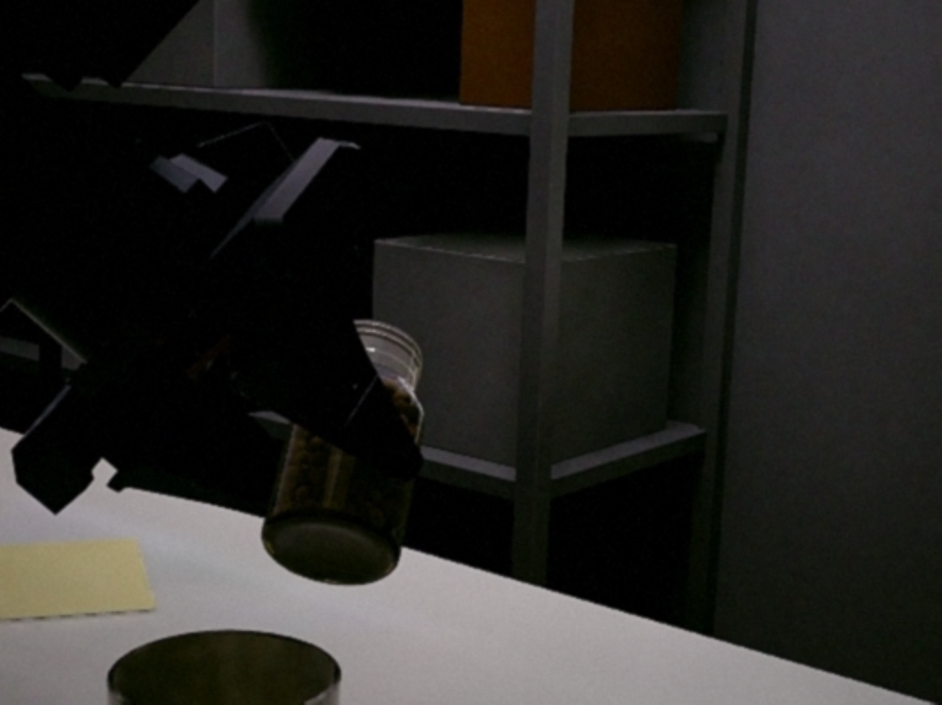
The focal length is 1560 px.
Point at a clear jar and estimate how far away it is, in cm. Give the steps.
Pixel: (357, 507)
Edge pixels: (270, 493), (406, 528)
Span in the image = √((406 − 270)² + (528 − 493)²) = 140 px
Physical span ≈ 4.7 cm
Distance = focal length × physical span / span in the image = 1560 × 4.7 / 140 = 52.4 cm
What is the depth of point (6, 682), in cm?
70.1
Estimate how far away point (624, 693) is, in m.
0.716
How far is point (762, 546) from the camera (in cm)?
208.9
